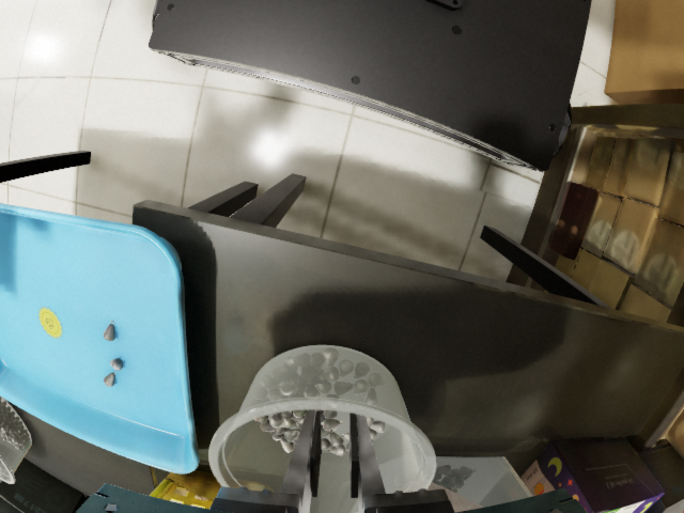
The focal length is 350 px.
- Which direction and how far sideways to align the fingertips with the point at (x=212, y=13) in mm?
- Left by 154mm
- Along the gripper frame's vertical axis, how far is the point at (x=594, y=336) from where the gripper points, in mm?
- Up by 27mm
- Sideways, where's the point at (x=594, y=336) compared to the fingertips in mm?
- Right by 188mm
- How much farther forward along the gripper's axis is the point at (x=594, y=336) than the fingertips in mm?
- About 42mm
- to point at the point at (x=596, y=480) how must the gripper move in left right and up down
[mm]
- Right by 216mm; down by 100mm
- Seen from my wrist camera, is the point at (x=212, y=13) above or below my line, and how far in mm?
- Up by 368mm
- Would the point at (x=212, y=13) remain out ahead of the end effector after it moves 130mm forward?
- Yes
